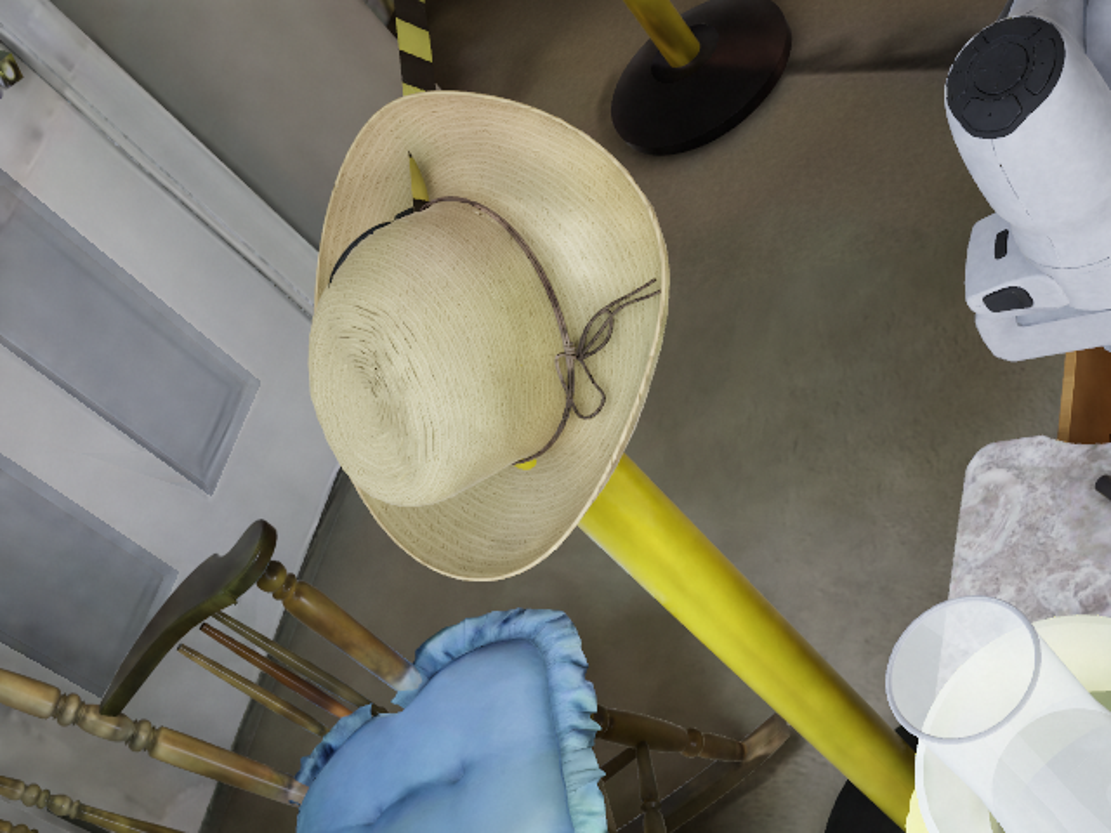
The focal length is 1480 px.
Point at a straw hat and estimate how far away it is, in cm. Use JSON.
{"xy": [394, 365], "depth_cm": 87.8}
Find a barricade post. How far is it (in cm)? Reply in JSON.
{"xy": [683, 78], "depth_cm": 250.3}
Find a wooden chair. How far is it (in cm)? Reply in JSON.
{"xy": [266, 781], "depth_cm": 155.6}
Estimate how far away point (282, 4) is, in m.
2.535
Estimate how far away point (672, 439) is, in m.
2.147
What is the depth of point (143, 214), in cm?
225.6
